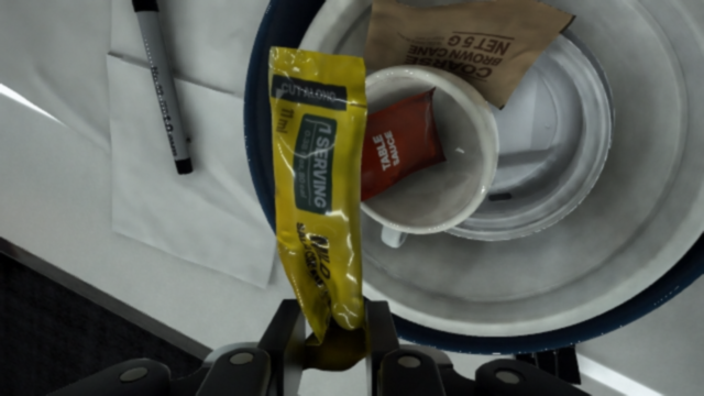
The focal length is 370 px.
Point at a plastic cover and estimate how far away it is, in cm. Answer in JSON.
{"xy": [543, 113], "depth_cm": 14.8}
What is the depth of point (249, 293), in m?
0.260
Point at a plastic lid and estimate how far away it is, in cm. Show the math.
Position in the image: (584, 107)
Opposite edges: (511, 238), (574, 44)
Size in the image = √((574 - 511)² + (238 - 44)²) = 204 px
Real size ≈ 7.8 cm
Distance from the camera = focal length × real size / size in the image = 370 × 7.8 / 204 = 14.1 cm
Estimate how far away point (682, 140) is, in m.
0.125
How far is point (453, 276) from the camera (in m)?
0.176
